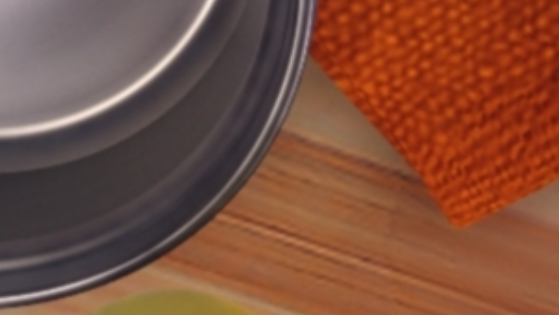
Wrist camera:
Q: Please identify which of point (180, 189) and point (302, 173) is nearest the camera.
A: point (180, 189)
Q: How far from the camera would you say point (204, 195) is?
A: around 15.0cm
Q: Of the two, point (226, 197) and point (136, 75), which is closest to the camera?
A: point (226, 197)
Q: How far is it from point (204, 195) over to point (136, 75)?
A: around 3.0cm
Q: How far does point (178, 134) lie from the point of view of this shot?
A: around 16.2cm
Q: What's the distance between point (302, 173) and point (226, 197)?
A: around 4.2cm
